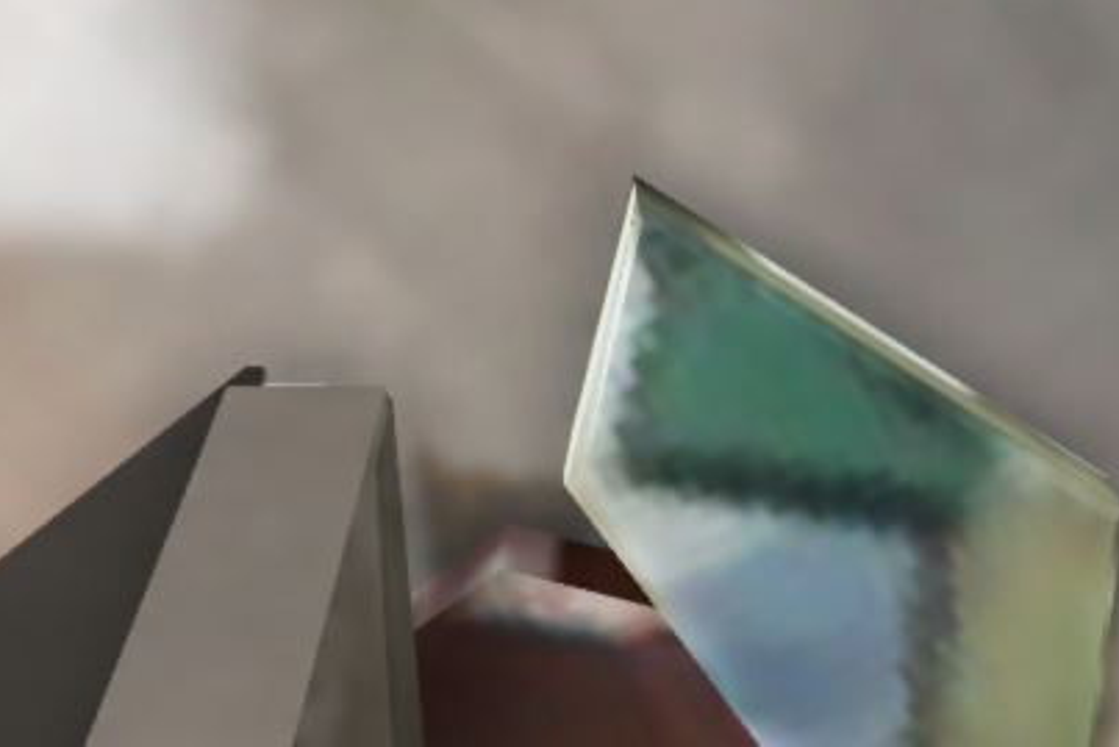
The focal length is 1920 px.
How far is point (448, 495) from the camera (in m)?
0.090
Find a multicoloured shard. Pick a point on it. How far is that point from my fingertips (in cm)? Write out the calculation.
Where the fingertips would meet: pixel (859, 652), depth ≈ 8.0 cm
Multicoloured shard: pixel (706, 420), depth ≈ 8.0 cm
Ahead = object depth - fingertip depth = 8.0 - 8.0 = 0.0 cm
Right of the fingertips ≈ -0.6 cm
Down from the fingertips ≈ -1.0 cm
Total distance = sqrt(ahead^2 + right^2 + down^2) = sqrt(0.0^2 + (-0.6)^2 + (-1.0)^2) = 1.2 cm
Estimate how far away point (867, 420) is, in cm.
8.1
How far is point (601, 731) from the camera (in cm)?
9.2
